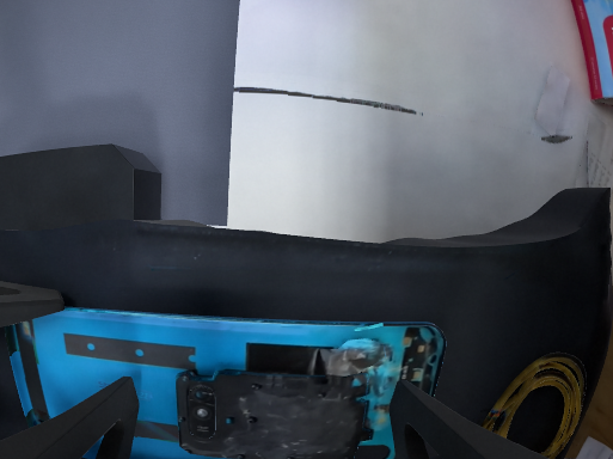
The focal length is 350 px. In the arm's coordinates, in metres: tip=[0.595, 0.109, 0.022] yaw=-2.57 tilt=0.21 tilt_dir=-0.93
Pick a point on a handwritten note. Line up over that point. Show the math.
Handwritten note: at (610, 142)
Spot straight below the gripper: (264, 389)
Offset right in the picture ≈ 0.365 m
Offset up in the picture ≈ 0.157 m
Picture right, in the arm's axes = (cos(yaw), sin(yaw)) = (cos(-2.57), sin(-2.57)) = (-0.841, -0.541)
Picture up, in the arm's axes = (-sin(yaw), cos(yaw)) = (0.541, -0.841)
Move = offset right * picture right + offset up * picture up = 0.365 * (-0.841, -0.541) + 0.157 * (0.541, -0.841) = (-0.222, -0.330) m
Target = tip + move = (0.595, 0.109) + (-0.222, -0.330) = (0.373, -0.221) m
Length of the move = sqrt((-0.222)^2 + (-0.330)^2) = 0.398 m
Lined up already (within 0.02 m)? 0.398 >= 0.02, so no
